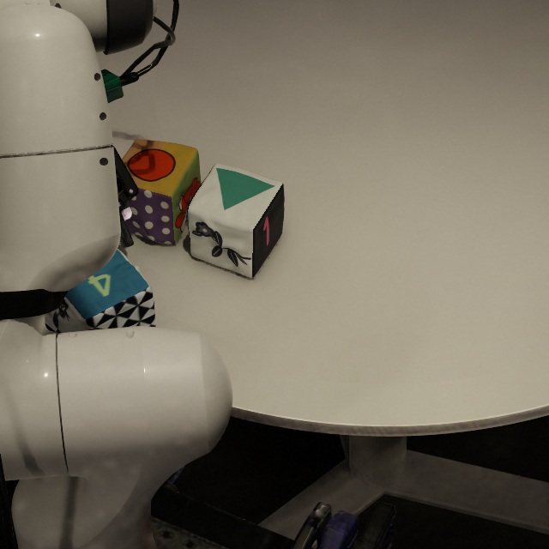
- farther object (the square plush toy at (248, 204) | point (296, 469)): Point (296, 469).
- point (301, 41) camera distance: 258 centimeters.
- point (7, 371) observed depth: 163 centimeters.
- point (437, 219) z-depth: 238 centimeters.
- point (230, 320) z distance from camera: 230 centimeters.
